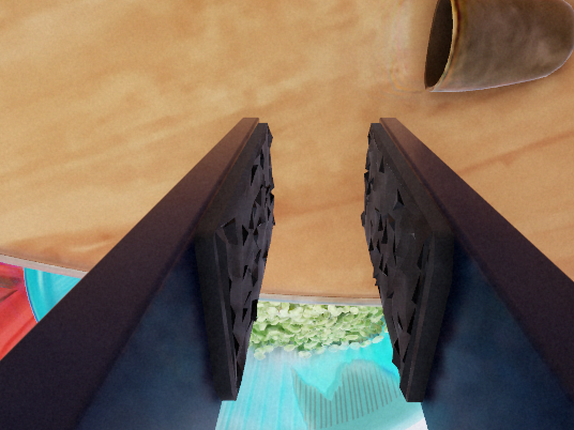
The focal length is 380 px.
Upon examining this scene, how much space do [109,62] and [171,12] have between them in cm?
2.6

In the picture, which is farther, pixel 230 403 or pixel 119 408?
pixel 230 403

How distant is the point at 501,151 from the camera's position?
119 millimetres

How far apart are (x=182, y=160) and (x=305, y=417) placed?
0.456m

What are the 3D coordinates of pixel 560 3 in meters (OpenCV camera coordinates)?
(0.069, -0.053, 0.093)

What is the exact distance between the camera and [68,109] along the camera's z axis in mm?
132

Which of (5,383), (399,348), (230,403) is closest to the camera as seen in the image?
(5,383)

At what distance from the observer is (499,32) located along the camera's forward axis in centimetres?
9.1

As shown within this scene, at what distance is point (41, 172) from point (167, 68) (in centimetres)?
6.5

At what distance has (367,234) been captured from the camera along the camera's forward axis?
0.082 meters

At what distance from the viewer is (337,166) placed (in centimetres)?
12.9

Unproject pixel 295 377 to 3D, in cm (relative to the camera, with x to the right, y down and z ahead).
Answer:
(1.3, 23.0, 53.6)

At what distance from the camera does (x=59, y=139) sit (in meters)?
0.138

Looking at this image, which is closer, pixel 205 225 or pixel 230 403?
pixel 205 225

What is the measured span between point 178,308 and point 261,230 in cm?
3.8

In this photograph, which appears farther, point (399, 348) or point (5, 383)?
point (399, 348)

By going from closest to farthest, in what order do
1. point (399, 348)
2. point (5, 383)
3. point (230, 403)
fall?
1. point (5, 383)
2. point (399, 348)
3. point (230, 403)

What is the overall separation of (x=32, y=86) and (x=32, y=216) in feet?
0.173

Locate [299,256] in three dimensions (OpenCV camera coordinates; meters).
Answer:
(0.005, 0.016, 0.149)

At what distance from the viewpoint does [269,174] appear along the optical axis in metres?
0.084

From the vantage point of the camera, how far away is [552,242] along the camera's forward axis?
132 millimetres

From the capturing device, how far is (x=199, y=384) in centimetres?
4.1

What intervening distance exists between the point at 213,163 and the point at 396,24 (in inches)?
3.11
